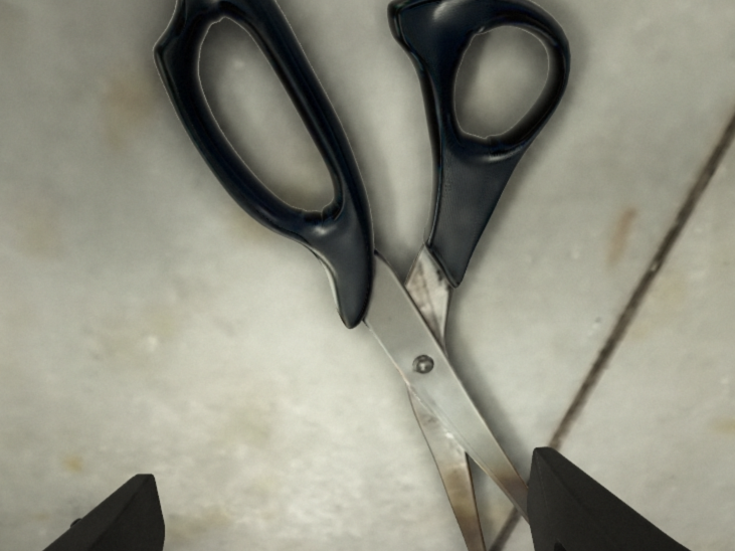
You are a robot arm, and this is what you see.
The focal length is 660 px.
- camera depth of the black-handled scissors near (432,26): 0.14 metres
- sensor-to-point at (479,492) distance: 0.21 metres
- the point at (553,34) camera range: 0.14 metres
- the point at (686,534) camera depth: 0.23 metres
